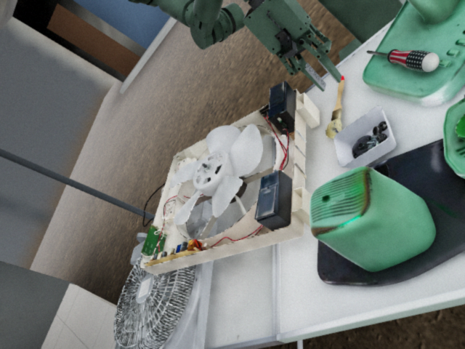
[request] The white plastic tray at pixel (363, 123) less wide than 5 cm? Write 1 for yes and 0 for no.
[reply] 0
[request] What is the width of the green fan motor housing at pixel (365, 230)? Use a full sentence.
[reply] The green fan motor housing at pixel (365, 230) is approximately 16.3 cm in width.
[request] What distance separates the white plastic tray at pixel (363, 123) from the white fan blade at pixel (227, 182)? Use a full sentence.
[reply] Measured point to point, the white plastic tray at pixel (363, 123) and the white fan blade at pixel (227, 182) are 29.6 cm apart.
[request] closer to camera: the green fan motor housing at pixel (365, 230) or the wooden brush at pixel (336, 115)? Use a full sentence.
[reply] Of the green fan motor housing at pixel (365, 230) and the wooden brush at pixel (336, 115), the lower depth value goes to the green fan motor housing.
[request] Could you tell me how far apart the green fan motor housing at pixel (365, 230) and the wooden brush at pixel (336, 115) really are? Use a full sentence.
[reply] The green fan motor housing at pixel (365, 230) and the wooden brush at pixel (336, 115) are 39.2 cm apart.
